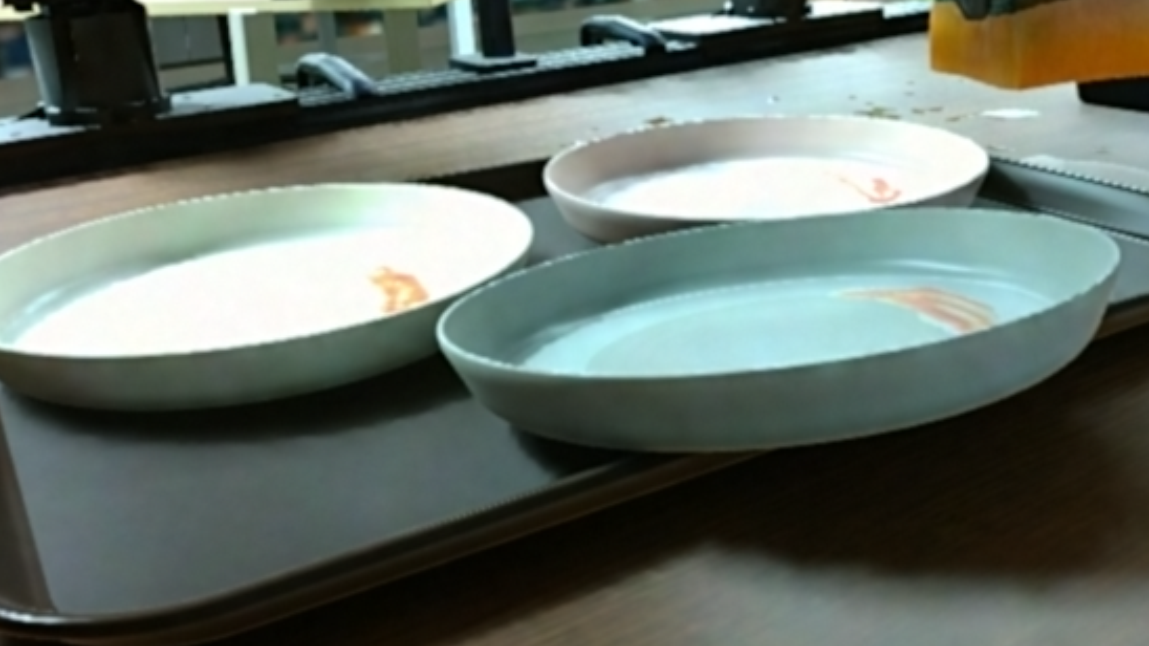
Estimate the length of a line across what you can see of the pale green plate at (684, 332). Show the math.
True size ≈ 15.4 cm
Edges: (457, 372), (1113, 290)
Size in the image = √((1113 - 457)² + (372 - 290)²) = 661 px
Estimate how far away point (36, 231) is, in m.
0.563
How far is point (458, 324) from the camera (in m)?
0.352
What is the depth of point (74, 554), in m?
0.281
